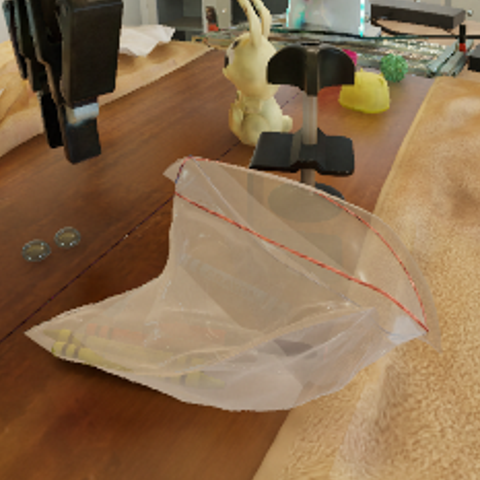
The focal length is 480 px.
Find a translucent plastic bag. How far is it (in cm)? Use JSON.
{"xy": [244, 289], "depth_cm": 19.4}
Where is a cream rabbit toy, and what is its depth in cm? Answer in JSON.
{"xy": [242, 118], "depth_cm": 40.9}
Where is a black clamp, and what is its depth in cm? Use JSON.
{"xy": [312, 58], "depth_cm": 20.5}
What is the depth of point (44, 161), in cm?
42.5
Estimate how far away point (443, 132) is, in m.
0.415
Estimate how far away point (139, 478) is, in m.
0.168
